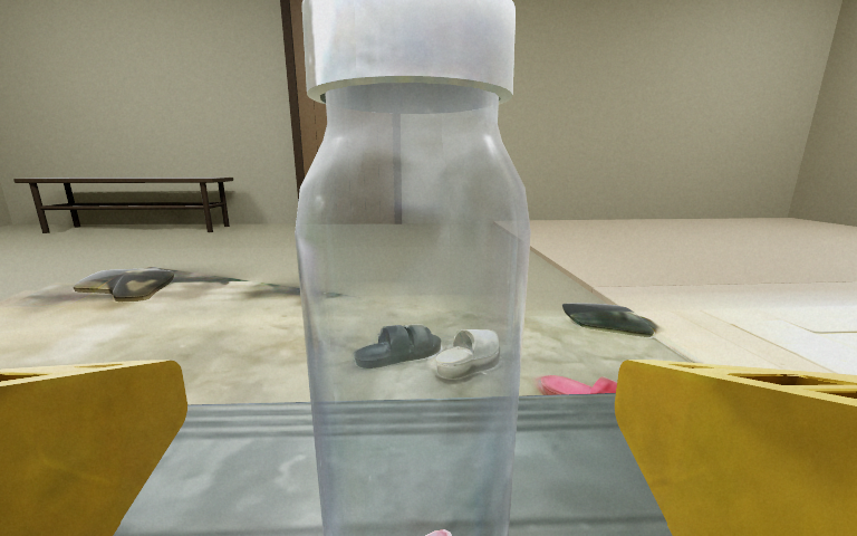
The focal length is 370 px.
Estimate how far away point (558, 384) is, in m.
0.921
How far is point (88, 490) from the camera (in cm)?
6.0
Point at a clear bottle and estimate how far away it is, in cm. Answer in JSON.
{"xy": [397, 361], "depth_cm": 5.7}
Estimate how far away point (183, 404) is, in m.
0.082
